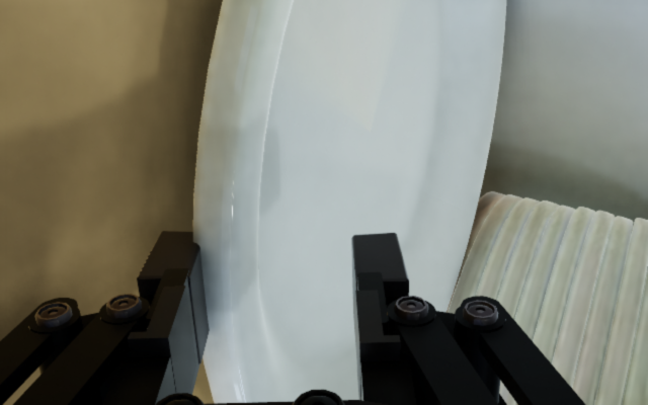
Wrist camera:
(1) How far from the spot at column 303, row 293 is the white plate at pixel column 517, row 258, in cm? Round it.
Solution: The white plate at pixel column 517, row 258 and the spot at column 303, row 293 sit about 13 centimetres from each other.
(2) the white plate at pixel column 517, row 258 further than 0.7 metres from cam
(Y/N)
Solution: N.
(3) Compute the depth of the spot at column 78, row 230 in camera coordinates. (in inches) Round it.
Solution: From the lens, the spot at column 78, row 230 is about 5 inches away.
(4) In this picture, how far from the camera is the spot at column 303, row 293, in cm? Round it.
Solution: The spot at column 303, row 293 is at a depth of 19 centimetres.
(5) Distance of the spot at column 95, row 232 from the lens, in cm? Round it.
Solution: The spot at column 95, row 232 lies at roughly 13 centimetres from the camera.
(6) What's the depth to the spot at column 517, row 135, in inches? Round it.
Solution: From where the picture was taken, the spot at column 517, row 135 is about 14 inches away.
